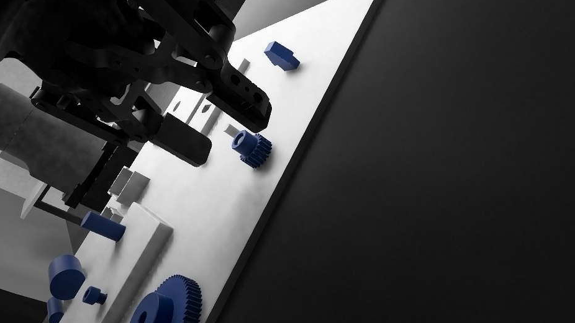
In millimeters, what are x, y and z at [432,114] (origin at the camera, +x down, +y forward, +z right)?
(-22, 179, 68)

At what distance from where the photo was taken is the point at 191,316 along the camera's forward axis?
22.0 cm

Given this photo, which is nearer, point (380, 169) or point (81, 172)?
point (380, 169)

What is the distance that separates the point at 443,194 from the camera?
15.2cm

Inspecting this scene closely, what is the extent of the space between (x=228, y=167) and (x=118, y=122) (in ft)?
0.310

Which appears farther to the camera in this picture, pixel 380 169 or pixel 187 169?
pixel 187 169

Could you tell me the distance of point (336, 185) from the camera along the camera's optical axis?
0.667 ft

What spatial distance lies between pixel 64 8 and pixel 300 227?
0.503 feet

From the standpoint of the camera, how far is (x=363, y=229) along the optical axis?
0.174 m

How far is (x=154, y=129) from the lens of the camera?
24.1 cm

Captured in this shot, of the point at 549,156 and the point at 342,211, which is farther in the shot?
the point at 342,211

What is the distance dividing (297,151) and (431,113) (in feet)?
0.291

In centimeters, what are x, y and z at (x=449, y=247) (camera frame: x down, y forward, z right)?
(3.1, 13.9, 5.9)

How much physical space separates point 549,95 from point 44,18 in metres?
0.215

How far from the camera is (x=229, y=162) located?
0.999ft

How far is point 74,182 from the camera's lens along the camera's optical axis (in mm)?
742

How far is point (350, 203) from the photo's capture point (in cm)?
18.8
